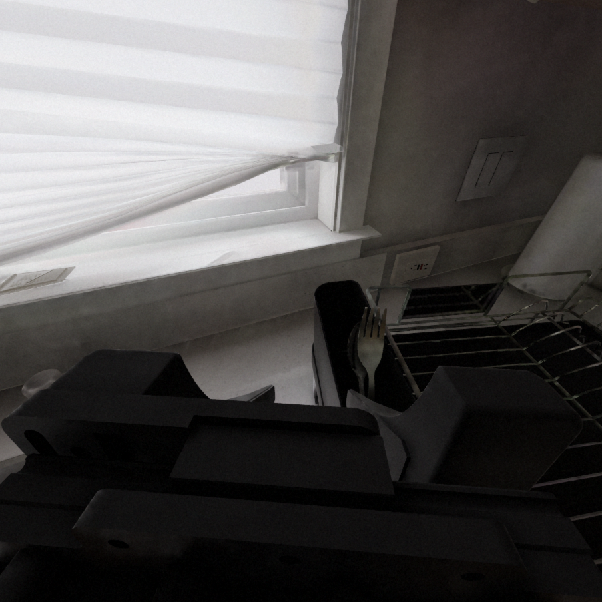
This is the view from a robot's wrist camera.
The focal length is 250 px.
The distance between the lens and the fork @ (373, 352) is 23.5 centimeters.
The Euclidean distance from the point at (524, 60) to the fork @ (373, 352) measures 58.4 centimeters.
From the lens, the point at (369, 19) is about 28.1 centimeters away.
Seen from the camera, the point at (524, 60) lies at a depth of 39.7 centimeters.
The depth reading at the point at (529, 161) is 54.9 centimeters.
